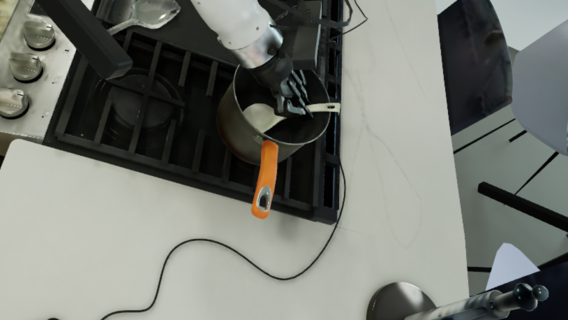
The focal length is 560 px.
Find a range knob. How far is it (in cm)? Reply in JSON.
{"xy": [22, 65], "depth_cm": 96.2}
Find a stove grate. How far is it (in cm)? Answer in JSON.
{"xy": [65, 138], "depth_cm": 93.7}
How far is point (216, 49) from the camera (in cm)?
115.8
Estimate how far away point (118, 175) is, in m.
0.962
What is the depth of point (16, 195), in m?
0.875
